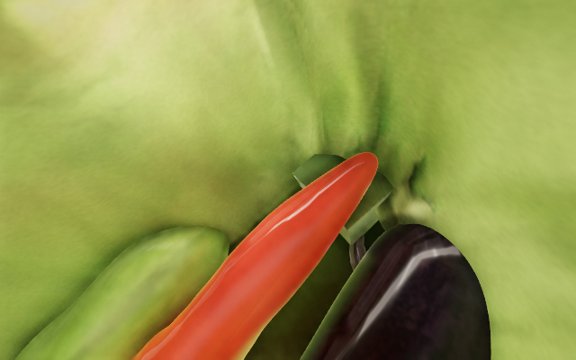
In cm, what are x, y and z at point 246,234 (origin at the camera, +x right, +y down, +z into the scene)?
(-2.3, 3.0, 10.5)

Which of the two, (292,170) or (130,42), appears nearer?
(130,42)

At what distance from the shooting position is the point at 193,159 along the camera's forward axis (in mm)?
78

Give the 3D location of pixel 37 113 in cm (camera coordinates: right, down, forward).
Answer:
(-6.6, -1.8, 5.1)

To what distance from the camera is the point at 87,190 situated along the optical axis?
0.067m

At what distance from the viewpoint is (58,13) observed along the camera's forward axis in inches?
1.72

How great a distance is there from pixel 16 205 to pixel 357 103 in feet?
0.374

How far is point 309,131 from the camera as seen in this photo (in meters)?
0.085

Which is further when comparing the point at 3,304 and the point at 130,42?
the point at 3,304

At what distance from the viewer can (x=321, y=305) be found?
0.300 ft

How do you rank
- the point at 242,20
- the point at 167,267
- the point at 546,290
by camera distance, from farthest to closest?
the point at 167,267
the point at 242,20
the point at 546,290

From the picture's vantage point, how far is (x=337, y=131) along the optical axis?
0.078 metres

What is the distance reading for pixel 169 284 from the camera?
3.15 inches

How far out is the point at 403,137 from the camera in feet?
0.200

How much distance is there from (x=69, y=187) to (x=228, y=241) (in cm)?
6.4

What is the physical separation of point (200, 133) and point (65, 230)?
6.2 cm

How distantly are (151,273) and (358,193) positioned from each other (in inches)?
3.40
